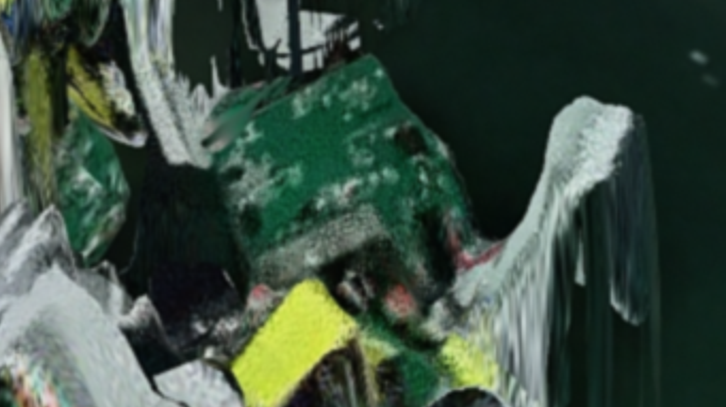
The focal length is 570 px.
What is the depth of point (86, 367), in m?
0.07
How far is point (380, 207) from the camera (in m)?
0.12
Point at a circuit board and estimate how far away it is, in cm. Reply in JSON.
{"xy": [316, 192], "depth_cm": 12.8}
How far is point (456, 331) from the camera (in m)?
0.10
